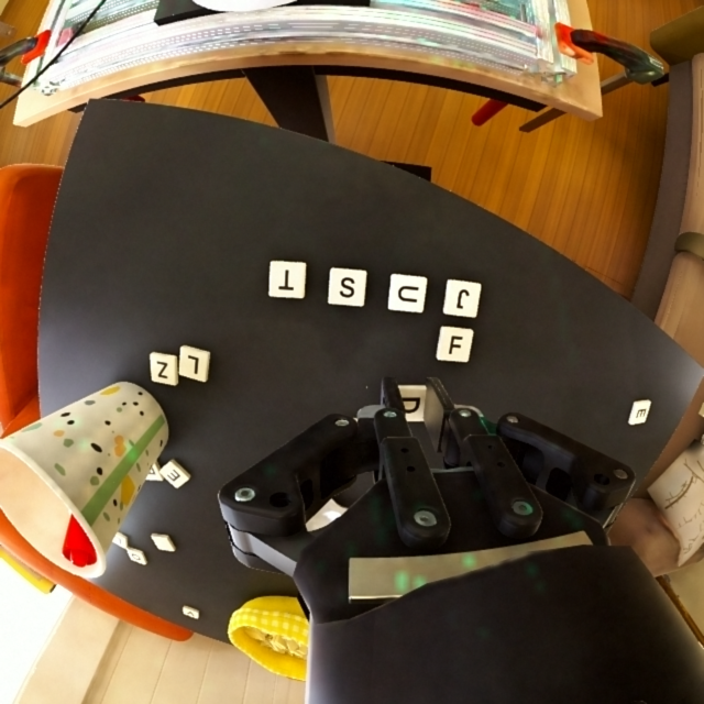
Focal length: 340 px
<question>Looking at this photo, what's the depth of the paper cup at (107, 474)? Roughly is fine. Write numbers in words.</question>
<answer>five inches</answer>
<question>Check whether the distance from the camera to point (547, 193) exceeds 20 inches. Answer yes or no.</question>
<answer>yes</answer>
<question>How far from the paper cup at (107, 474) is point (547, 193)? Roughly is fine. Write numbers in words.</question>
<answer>fifty-two inches</answer>
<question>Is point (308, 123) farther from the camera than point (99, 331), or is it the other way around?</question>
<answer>point (308, 123)</answer>
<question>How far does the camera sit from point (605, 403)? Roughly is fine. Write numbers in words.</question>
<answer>eight inches</answer>
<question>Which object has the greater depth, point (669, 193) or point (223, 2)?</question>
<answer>point (669, 193)</answer>
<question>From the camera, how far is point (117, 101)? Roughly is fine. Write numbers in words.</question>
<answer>six inches</answer>
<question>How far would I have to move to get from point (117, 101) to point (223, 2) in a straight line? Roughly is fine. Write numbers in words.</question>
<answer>four inches</answer>
